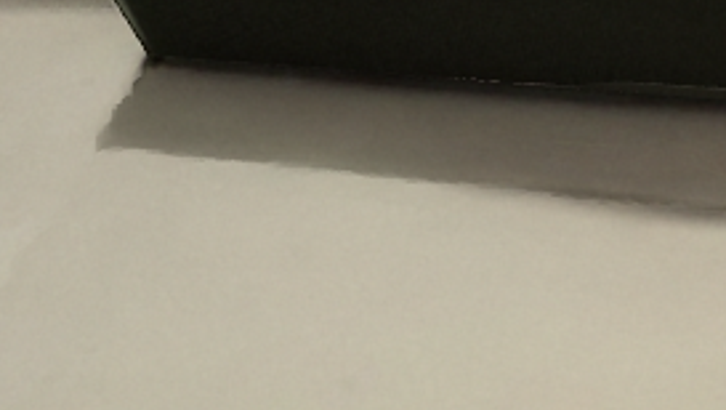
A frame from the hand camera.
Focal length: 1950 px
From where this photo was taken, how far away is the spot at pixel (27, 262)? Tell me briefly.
Depth: 0.514 m.
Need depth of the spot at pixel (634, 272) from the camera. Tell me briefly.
Roughly 0.437 m from the viewpoint.
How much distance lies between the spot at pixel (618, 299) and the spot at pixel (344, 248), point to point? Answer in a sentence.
It comes to 0.076 m.
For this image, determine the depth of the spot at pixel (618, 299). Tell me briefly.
Approximately 0.433 m.
